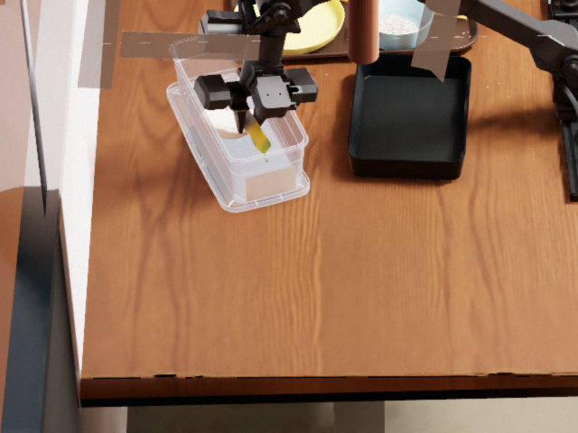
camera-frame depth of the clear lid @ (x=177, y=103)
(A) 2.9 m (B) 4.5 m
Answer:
(B) 4.5 m
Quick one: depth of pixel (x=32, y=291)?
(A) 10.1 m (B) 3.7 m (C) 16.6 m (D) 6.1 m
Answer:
(B) 3.7 m
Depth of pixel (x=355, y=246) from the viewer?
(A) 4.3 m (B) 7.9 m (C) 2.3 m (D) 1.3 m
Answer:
(A) 4.3 m
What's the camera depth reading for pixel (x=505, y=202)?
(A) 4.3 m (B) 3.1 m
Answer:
(A) 4.3 m
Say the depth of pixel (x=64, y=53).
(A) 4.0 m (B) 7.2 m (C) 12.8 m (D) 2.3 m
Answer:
(A) 4.0 m
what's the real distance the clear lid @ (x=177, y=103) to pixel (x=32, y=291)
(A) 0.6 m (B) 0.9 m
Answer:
(B) 0.9 m
